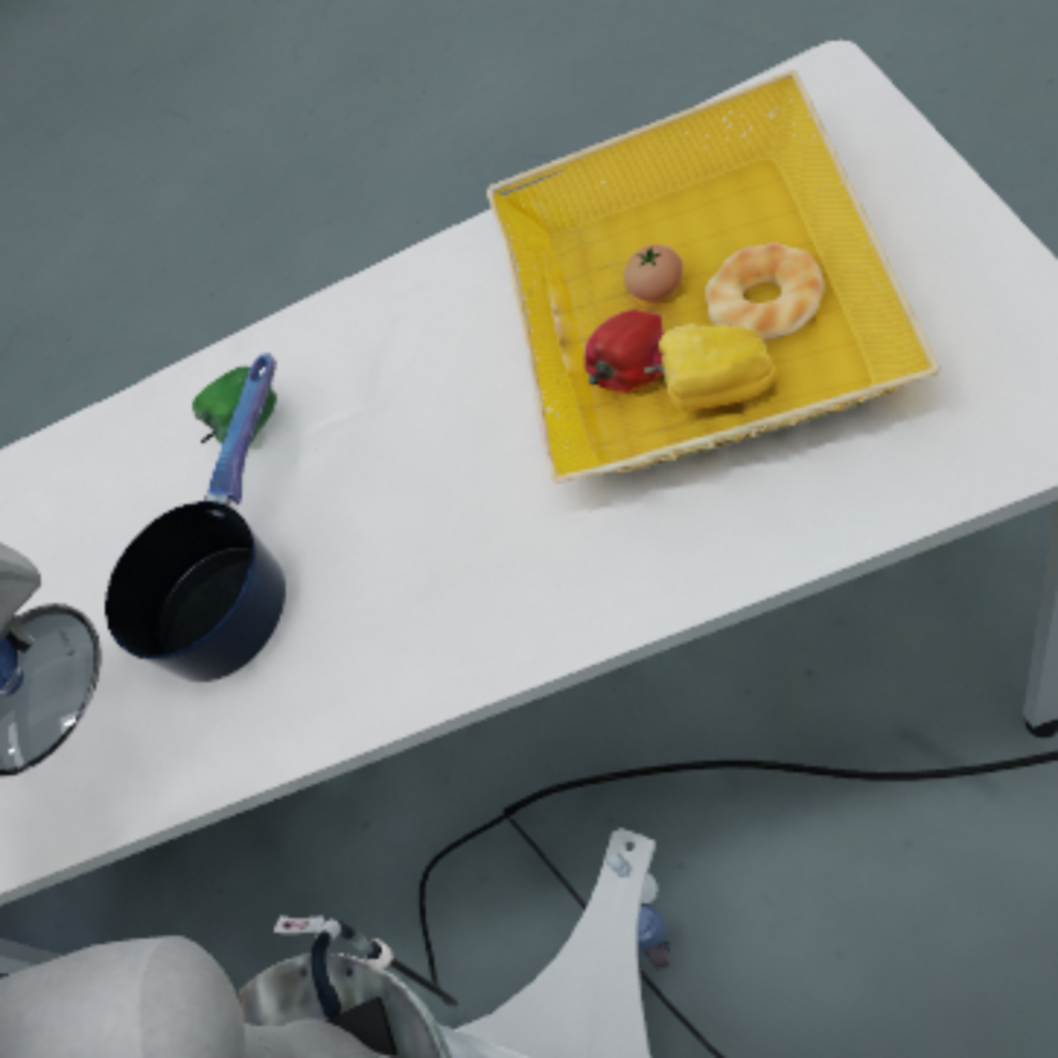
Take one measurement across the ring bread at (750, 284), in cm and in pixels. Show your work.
True size ≈ 10.4 cm
Endpoints: (714, 274), (818, 305)
Apparent size = √((818 − 714)² + (305 − 274)²) = 109 px
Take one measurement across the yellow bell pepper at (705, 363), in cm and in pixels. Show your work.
True size ≈ 8.9 cm
Endpoints: (665, 372), (765, 352)
Apparent size = √((765 − 665)² + (372 − 352)²) = 102 px
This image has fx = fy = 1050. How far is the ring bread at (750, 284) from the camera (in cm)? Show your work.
Depth = focal length × true size / apparent size = 1050 × 10.4 / 109 = 100.2 cm
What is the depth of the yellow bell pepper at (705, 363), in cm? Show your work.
Depth = focal length × true size / apparent size = 1050 × 8.9 / 102 = 91.6 cm
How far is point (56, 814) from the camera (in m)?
1.064
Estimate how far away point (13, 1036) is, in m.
0.512
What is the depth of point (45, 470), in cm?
135.8
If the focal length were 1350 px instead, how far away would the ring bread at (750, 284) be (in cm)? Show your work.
Depth = focal length × true size / apparent size = 1350 × 10.4 / 109 = 128.8 cm
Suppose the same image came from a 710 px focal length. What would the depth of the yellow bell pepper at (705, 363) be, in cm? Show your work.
Depth = focal length × true size / apparent size = 710 × 8.9 / 102 = 62.0 cm
